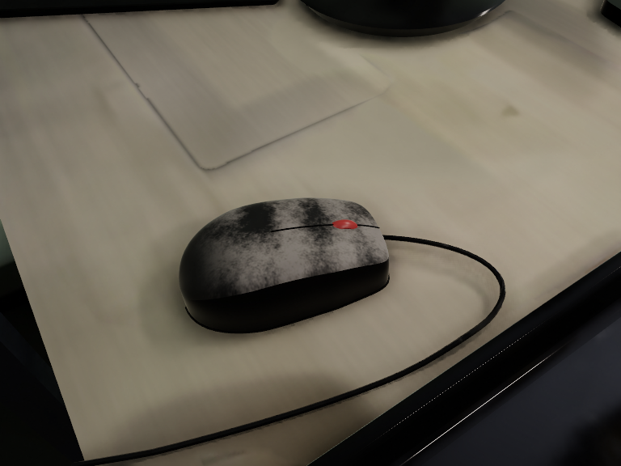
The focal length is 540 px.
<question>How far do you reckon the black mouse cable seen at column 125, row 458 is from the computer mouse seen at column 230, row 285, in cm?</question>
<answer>Roughly 8.3 centimetres.</answer>
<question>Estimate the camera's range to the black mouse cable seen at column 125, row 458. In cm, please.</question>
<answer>Roughly 22.5 centimetres.</answer>
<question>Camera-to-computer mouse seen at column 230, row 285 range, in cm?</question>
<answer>Roughly 24.7 centimetres.</answer>
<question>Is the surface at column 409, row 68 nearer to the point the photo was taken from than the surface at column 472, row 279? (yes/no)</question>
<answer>No.</answer>
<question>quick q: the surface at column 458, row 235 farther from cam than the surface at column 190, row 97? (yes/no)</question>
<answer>No.</answer>
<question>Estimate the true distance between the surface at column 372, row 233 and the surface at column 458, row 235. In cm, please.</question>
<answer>Roughly 5.7 centimetres.</answer>
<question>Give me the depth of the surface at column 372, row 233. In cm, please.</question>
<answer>Roughly 27.6 centimetres.</answer>
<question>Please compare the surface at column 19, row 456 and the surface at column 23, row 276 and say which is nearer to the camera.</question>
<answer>The surface at column 23, row 276.</answer>
